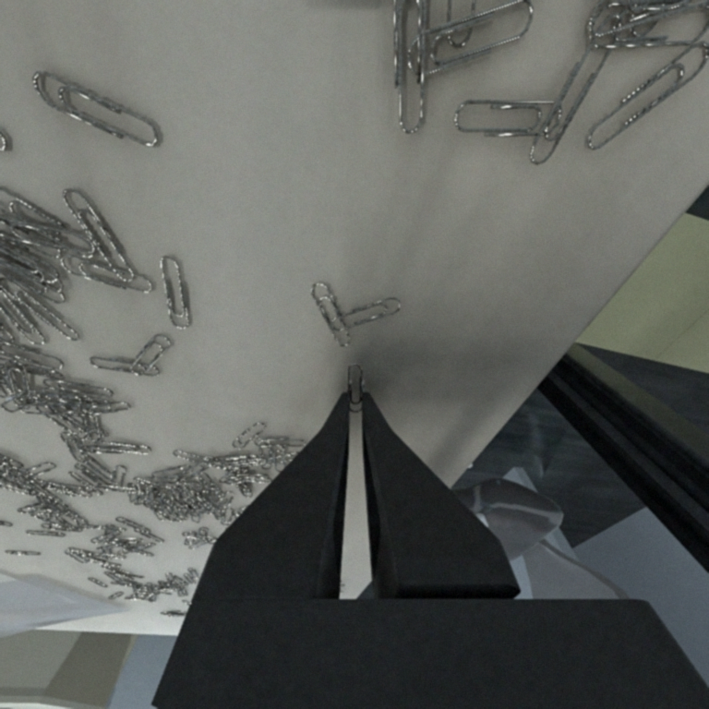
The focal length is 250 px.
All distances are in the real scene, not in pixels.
[request] Can you measure the point at (11, 367) to the point at (603, 398)? Round it. Don't use digits.
[reply] sixty-eight centimetres
[request] Does the point at (29, 284) lie farther from the camera than the point at (88, 431)? (yes/no)
[reply] no
[request] Range to the point at (493, 486)? Round it. Don't use digits.
[reply] seventy centimetres
[request] Which one is more distant from the lens: the point at (11, 367) or the point at (537, 605)?
[reply] the point at (11, 367)
